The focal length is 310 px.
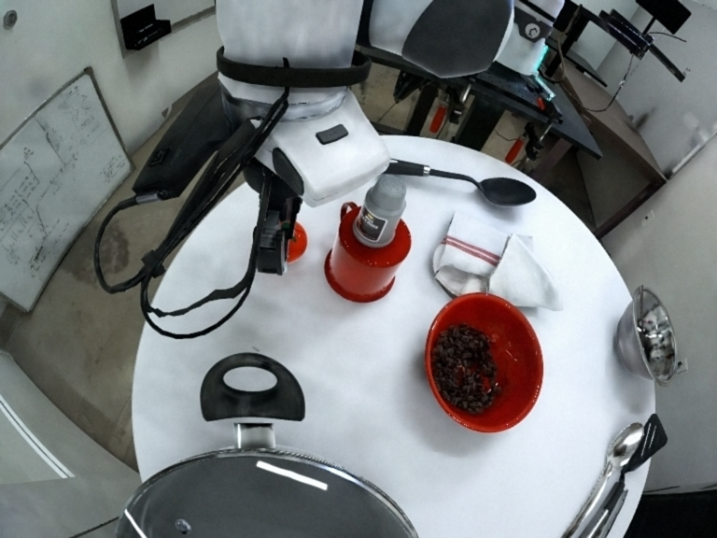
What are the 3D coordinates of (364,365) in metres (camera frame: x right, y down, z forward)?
(0.007, 0.109, 0.340)

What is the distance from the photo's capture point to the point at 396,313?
37.8cm

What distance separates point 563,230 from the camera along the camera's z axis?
1.752 feet

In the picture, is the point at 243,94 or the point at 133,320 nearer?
the point at 243,94

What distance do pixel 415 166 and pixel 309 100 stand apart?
33.6 cm

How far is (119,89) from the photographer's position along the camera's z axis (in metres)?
0.945

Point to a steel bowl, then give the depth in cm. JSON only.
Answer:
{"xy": [659, 319], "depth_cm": 42.1}

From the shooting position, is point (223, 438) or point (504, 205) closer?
point (223, 438)

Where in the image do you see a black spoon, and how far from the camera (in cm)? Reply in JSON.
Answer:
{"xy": [497, 189], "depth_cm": 52.1}

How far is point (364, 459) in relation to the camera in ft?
0.951

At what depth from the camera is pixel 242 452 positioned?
0.179m

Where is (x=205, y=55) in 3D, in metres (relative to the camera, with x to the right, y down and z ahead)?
(-0.916, -1.280, 1.394)

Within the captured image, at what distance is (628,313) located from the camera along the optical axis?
0.402 metres

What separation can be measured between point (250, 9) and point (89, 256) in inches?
56.12

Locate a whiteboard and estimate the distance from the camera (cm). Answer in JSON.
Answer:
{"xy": [56, 170], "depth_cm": 78.3}

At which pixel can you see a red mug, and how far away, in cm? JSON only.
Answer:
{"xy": [343, 268], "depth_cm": 33.6}

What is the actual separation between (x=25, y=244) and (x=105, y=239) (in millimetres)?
388

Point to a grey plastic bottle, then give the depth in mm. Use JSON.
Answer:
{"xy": [381, 216], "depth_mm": 275}

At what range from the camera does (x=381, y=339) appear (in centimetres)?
35.8

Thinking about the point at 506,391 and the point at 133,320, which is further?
the point at 133,320

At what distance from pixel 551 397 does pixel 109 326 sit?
4.377 feet

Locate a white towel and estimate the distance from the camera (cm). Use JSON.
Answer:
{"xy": [464, 242], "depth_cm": 41.4}

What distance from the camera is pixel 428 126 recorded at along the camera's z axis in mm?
1821
